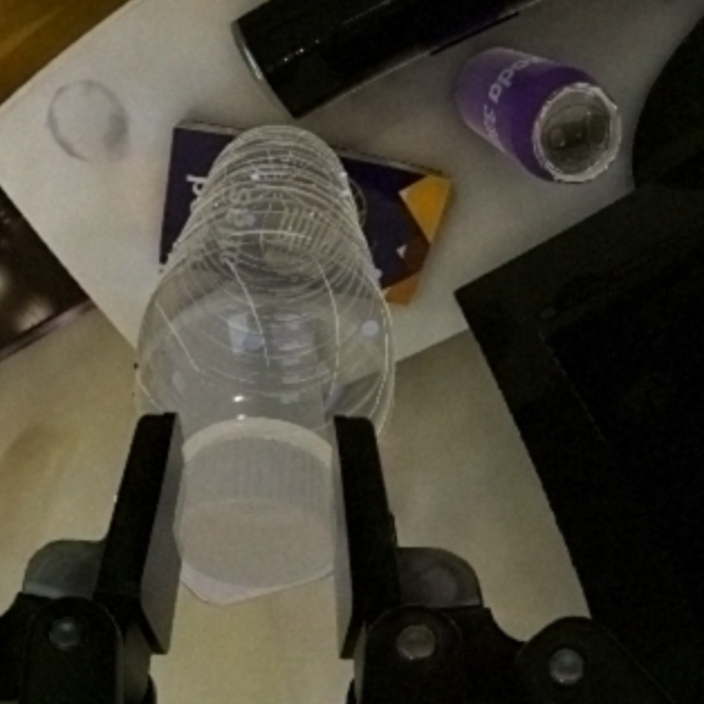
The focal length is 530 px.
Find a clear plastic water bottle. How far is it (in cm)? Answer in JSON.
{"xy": [225, 357], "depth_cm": 9.5}
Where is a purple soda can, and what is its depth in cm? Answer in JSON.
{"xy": [536, 124], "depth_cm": 22.7}
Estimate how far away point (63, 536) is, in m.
0.577
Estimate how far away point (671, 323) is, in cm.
24.2
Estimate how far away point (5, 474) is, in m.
0.777
